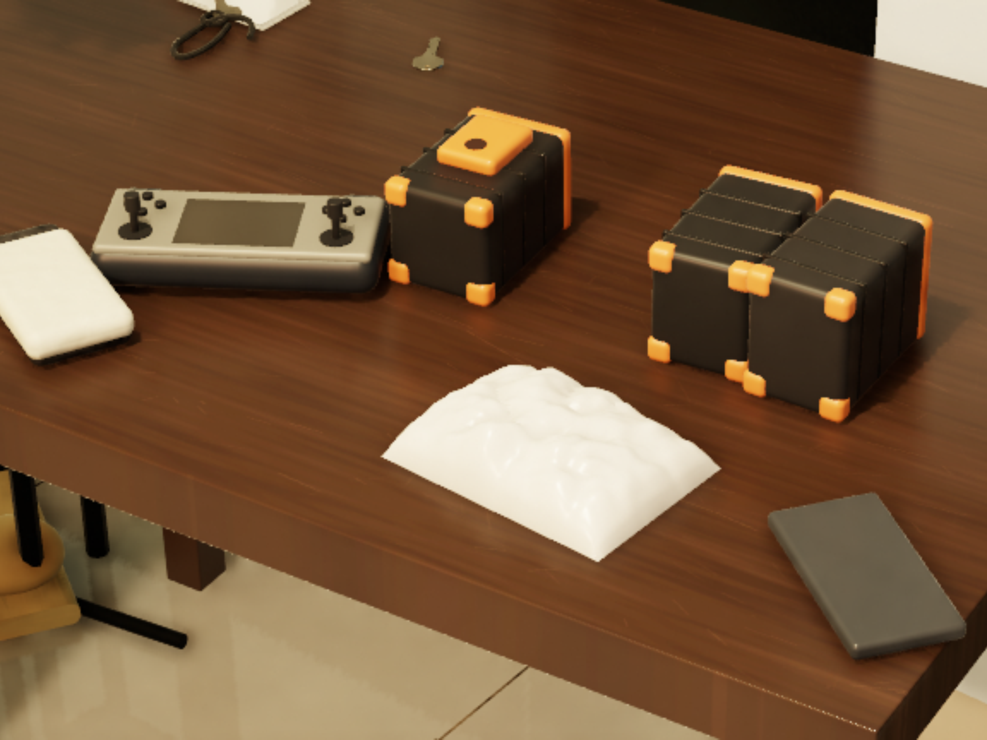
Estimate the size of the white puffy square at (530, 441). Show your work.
Real span ≈ 16.4 cm
Opposite edges: (443, 399), (668, 508)
Span in pixels = √((668 − 443)² + (508 − 399)²) = 250 px
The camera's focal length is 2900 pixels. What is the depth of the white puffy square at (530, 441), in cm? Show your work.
Depth = focal length × real span / span in pixels = 2900 × 16.4 / 250 = 190.2 cm
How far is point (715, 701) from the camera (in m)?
1.67
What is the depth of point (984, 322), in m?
1.97
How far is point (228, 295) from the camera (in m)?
2.00
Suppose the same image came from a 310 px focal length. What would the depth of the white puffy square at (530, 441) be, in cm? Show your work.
Depth = focal length × real span / span in pixels = 310 × 16.4 / 250 = 20.3 cm
